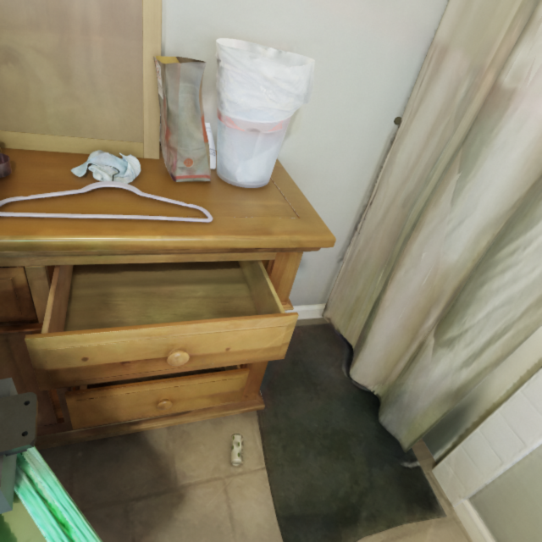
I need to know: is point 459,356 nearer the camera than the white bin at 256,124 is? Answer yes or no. No
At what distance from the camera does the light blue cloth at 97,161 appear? About 36.7 inches.
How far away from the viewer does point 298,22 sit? I'd say 41.3 inches.
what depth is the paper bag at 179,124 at It's 35.3 inches away.
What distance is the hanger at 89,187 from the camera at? That's 33.0 inches.
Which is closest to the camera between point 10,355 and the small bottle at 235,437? Point 10,355.
